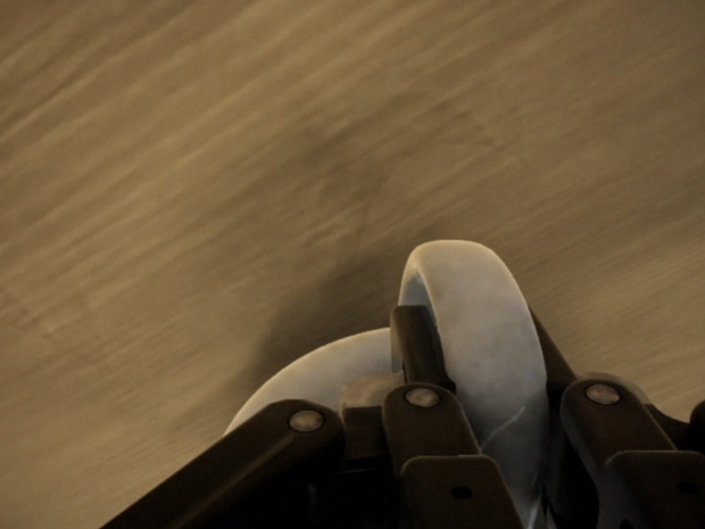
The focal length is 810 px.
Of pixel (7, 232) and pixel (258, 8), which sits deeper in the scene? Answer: pixel (7, 232)
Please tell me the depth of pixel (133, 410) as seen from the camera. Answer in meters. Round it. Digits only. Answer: 0.26
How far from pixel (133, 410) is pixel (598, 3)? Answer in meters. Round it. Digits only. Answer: 0.18
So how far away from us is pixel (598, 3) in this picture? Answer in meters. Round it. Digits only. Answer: 0.18
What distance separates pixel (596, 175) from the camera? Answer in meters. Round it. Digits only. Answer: 0.21
